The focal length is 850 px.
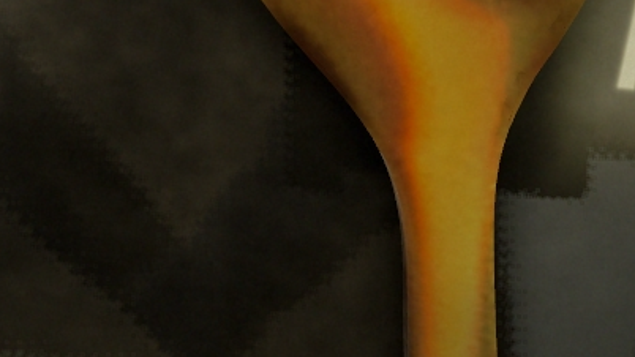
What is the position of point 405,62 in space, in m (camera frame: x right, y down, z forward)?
(0.016, -0.021, 0.155)

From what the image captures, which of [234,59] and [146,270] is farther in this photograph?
[146,270]

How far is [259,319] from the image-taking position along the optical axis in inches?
7.70

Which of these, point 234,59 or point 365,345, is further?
point 365,345

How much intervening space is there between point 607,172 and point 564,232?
0.02 metres

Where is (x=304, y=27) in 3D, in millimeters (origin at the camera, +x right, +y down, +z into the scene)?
(-2, -27, 151)

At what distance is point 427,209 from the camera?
6.38 inches

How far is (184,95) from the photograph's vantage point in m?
0.17

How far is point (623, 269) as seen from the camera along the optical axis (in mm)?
177

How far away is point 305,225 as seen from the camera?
0.601 ft

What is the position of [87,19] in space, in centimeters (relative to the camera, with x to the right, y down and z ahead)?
(-4.5, -3.1, 17.0)

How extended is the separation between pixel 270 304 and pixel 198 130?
0.04 meters

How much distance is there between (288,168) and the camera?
0.584 ft

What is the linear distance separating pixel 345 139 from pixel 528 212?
1.62 inches

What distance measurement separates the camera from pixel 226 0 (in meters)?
0.16

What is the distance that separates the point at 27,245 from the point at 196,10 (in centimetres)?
7.0

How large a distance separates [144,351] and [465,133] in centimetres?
9.8

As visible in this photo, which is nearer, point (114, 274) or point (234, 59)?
point (234, 59)

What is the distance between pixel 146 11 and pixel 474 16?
6.4 cm

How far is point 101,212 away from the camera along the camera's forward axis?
0.19 meters

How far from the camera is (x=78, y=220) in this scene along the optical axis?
0.626 ft
